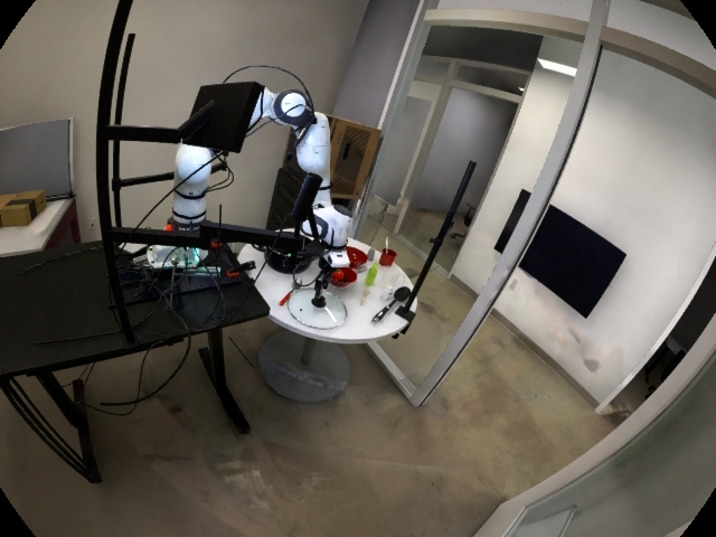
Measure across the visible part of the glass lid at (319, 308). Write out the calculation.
Physical size ≈ 23.9 cm
Edges: (287, 302), (346, 314)
Size in pixels = √((346 − 287)² + (314 − 302)²) = 60 px
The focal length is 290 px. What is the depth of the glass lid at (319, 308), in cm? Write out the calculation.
Depth = focal length × physical size ÷ size in pixels = 290 × 23.9 ÷ 60 = 115.5 cm
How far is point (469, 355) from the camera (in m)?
2.298
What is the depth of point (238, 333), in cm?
180.4
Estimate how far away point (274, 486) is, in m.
1.052
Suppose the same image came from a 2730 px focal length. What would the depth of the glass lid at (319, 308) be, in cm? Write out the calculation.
Depth = focal length × physical size ÷ size in pixels = 2730 × 23.9 ÷ 60 = 1087.4 cm
